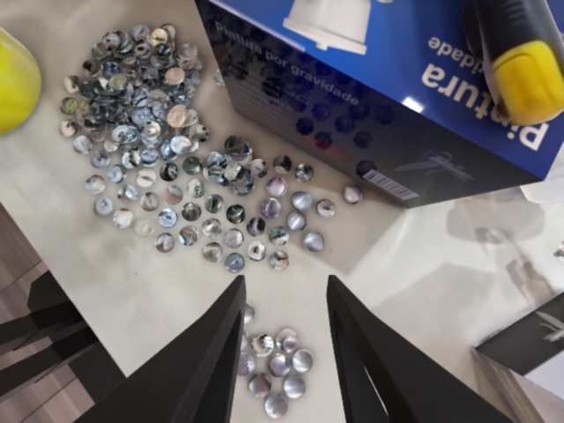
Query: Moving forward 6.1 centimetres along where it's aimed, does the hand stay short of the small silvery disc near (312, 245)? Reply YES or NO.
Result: YES.
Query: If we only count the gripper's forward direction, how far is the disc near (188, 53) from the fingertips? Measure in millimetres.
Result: 210 millimetres.
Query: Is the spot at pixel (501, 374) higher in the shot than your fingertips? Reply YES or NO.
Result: NO.
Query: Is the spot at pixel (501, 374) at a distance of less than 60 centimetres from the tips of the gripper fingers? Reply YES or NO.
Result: YES.
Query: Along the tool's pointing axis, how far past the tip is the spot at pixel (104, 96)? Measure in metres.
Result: 0.201 metres.
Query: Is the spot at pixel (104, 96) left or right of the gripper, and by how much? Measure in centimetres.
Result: Left 19.5 centimetres.
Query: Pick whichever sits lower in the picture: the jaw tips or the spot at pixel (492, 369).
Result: The spot at pixel (492, 369).
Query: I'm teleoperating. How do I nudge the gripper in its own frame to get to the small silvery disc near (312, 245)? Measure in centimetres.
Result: Right 2.9 centimetres / down 6.0 centimetres / forward 11.1 centimetres.
